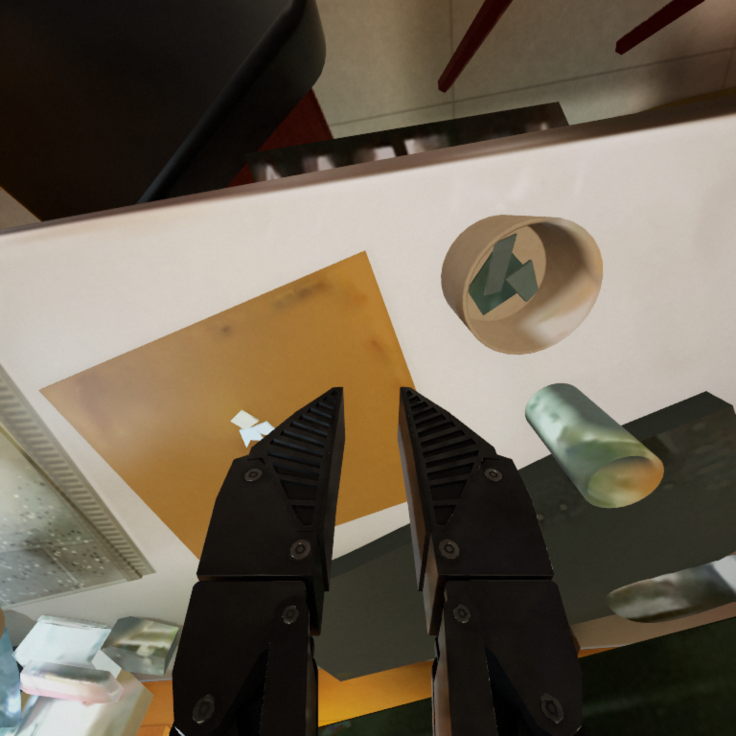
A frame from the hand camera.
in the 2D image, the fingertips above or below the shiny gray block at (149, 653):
above
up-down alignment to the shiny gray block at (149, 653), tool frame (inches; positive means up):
-12.5
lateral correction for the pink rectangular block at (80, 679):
left
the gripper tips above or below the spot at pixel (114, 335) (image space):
below
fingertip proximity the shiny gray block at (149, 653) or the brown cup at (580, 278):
brown cup
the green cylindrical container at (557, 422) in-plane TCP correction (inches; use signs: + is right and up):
(4.2, -1.2)
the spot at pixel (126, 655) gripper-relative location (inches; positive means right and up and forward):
(-9.5, -12.5, 1.6)
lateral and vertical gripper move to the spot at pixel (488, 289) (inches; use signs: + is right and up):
(2.5, 1.6)
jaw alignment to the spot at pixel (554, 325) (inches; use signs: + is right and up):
(3.4, 1.1)
